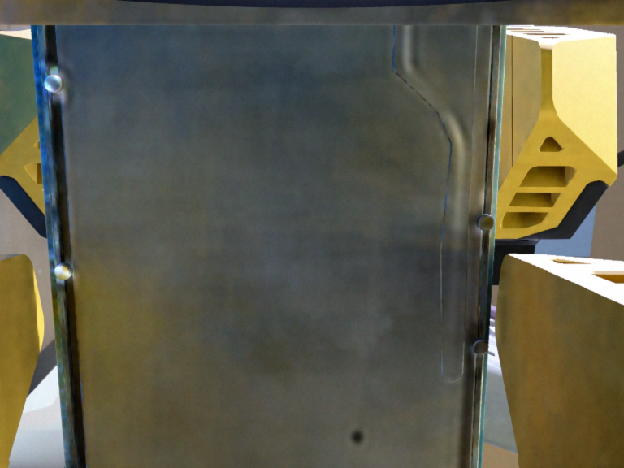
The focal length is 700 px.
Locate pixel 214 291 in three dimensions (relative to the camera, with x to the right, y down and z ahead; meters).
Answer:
(-0.014, 0.008, 0.104)

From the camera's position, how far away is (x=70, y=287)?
10.5 cm

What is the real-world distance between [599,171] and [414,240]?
2.96 inches

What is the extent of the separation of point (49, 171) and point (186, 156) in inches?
0.78

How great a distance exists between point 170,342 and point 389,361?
33 mm

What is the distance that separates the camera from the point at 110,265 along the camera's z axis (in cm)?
10.3

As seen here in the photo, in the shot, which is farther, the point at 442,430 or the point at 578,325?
the point at 442,430

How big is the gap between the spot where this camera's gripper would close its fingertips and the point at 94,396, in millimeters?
32

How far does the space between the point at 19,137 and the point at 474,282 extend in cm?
9.9

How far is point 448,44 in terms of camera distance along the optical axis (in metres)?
0.097

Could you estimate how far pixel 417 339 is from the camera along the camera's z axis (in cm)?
10.6

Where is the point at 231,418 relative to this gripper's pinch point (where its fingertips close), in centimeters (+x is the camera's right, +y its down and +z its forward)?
(-0.6, 2.1, 0.1)

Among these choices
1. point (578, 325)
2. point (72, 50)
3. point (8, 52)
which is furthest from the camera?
point (8, 52)

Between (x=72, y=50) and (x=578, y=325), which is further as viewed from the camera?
(x=72, y=50)

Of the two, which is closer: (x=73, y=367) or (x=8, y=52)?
(x=73, y=367)

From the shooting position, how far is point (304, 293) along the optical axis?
104 millimetres

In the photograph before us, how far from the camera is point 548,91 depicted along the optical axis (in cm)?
13.6

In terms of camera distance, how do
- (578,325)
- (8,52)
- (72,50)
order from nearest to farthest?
(578,325), (72,50), (8,52)

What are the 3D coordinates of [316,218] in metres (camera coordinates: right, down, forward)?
(0.001, -0.002, 0.102)

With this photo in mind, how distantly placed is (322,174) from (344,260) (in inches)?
0.52

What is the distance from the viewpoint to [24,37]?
14.6cm

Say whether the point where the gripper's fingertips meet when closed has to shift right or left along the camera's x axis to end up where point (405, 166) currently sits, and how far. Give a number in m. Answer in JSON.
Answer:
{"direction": "right", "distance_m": 0.020}

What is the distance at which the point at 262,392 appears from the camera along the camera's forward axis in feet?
0.351

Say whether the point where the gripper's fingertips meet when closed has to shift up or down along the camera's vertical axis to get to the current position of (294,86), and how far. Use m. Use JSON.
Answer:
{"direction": "up", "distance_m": 0.028}

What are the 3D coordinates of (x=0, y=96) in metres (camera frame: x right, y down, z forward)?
(-0.068, -0.030, 0.155)

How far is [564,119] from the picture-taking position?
0.458ft

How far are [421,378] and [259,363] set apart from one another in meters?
0.025
